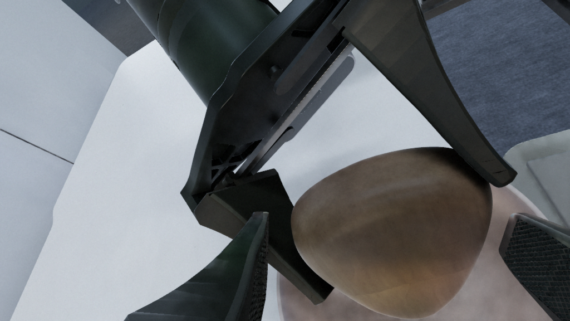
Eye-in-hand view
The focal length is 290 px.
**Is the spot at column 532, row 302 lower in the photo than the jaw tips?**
yes

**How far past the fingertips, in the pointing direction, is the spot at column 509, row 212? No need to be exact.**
3 cm

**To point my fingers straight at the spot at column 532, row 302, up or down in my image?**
down

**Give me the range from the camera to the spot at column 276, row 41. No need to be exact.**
11 cm

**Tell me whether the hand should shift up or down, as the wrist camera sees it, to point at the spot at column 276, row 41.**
up

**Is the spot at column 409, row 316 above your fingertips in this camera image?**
no

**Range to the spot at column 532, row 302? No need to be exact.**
15 cm

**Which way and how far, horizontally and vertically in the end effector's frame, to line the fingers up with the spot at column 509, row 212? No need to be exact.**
right: 8 cm and down: 1 cm

